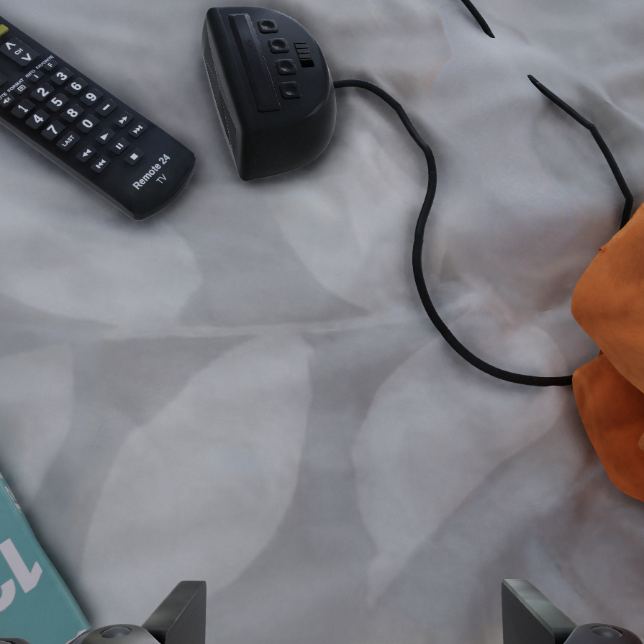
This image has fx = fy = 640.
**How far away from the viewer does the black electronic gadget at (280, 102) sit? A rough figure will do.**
34 cm.

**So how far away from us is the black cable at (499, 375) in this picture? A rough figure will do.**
32 cm.

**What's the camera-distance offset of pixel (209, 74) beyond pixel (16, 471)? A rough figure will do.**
7 cm.

